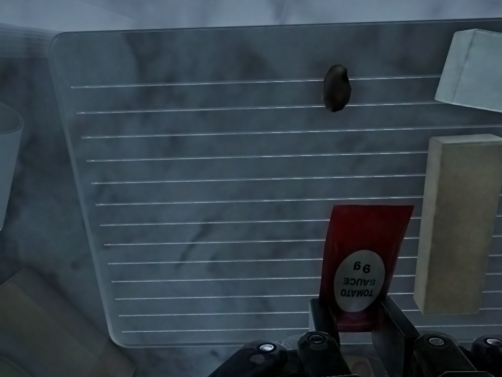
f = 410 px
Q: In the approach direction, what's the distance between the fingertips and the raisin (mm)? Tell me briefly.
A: Roughly 7 mm.
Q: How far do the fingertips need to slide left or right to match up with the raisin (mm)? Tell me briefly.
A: 8 mm to the left to line up with the raisin.
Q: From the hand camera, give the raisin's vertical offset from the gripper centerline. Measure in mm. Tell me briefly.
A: 87 mm up in the wrist view.
